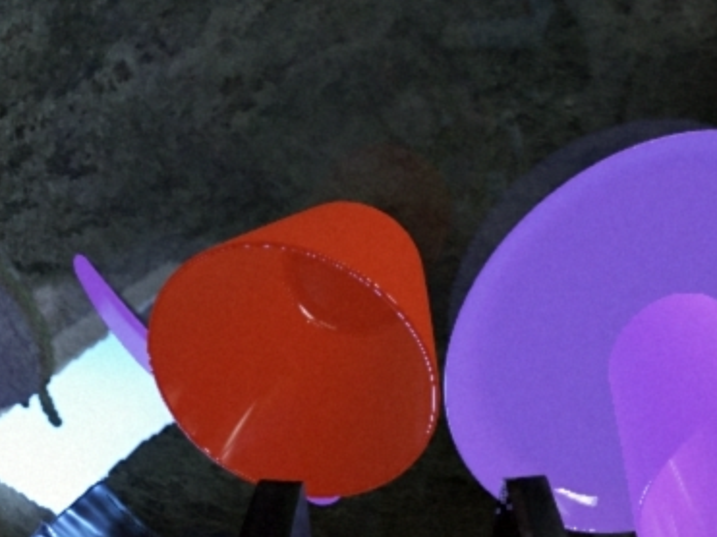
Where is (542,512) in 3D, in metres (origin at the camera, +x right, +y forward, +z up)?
(0.026, 0.069, -0.038)

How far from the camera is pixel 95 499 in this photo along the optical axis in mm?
301

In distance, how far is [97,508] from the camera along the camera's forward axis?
0.304 meters

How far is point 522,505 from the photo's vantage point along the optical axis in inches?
2.77

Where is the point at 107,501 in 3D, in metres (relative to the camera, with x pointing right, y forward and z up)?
(-0.165, 0.299, -0.163)

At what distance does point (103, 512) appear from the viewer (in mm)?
304

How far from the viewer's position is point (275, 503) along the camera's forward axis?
7.4cm

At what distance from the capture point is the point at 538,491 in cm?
7.3

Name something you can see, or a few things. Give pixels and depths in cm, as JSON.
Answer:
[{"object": "red cup", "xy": [254, 377], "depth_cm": 17.1}, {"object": "purple utensil", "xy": [116, 319], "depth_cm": 23.7}]

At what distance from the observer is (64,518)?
325 mm

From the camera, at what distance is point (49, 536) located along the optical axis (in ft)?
1.131
